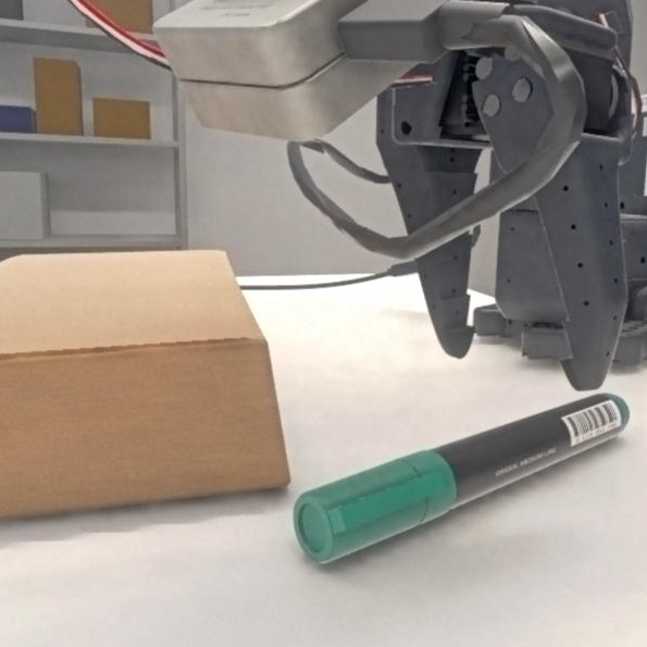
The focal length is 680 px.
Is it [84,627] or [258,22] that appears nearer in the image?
[258,22]

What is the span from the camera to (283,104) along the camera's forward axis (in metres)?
0.129

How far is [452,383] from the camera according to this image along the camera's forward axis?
307mm

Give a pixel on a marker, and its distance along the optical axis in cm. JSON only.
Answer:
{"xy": [551, 443], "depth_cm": 20.3}

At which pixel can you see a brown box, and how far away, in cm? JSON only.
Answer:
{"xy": [120, 364], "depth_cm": 18.6}

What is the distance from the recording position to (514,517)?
0.183m

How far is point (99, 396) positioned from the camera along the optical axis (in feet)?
0.612

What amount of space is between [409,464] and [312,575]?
3.6cm

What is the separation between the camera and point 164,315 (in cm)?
22.4

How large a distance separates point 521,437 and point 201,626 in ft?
0.336

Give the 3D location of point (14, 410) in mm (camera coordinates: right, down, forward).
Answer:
(-76, 21, 183)

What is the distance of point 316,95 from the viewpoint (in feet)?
0.418

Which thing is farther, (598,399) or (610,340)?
(598,399)

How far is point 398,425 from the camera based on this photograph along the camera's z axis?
0.254 m

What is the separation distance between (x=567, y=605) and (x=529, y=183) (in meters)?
0.094

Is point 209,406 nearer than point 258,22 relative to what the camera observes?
No

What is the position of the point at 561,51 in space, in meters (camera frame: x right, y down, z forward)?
(0.035, -0.040, 0.095)

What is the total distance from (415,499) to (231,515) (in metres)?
0.054

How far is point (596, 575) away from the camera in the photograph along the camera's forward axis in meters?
0.154
